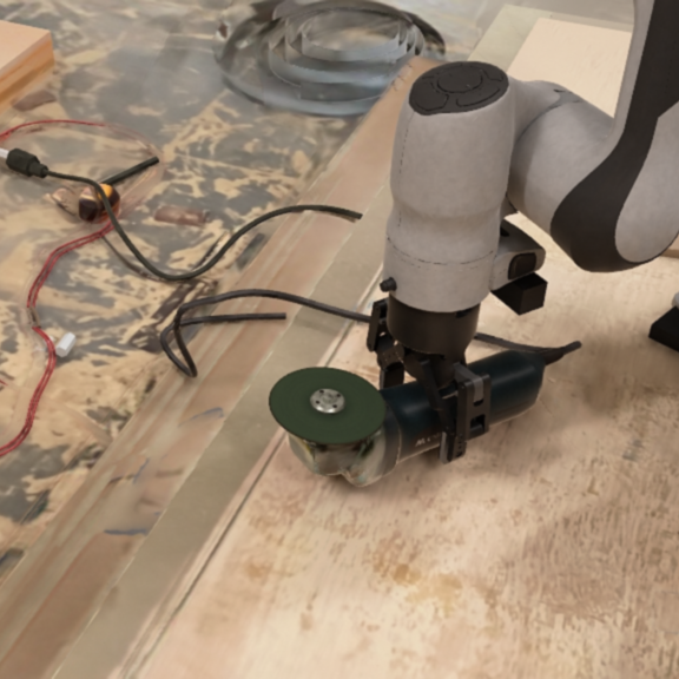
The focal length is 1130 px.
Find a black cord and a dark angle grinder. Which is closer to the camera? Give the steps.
Black cord: at (180, 343), depth ~ 124.8 cm
Dark angle grinder: at (322, 409), depth ~ 92.6 cm
Compare the depths: 92.6 < 124.8
Answer: dark angle grinder
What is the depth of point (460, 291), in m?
0.874
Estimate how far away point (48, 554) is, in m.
1.123
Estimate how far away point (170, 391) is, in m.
1.312
